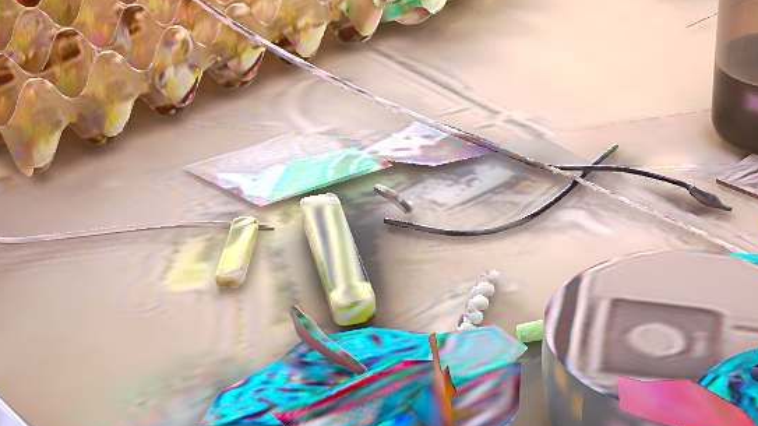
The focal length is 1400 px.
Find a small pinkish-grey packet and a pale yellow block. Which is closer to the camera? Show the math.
Small pinkish-grey packet: pixel (755, 171), depth ≈ 81.5 cm
Pale yellow block: pixel (342, 295), depth ≈ 70.6 cm
Depths: 70.6 < 81.5
Closer: pale yellow block
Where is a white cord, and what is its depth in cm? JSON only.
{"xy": [606, 192], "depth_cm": 79.7}
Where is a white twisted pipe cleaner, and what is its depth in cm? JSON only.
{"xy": [487, 275], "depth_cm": 72.4}
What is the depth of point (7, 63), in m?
0.893
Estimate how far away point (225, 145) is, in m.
0.874
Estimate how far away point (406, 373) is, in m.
0.629
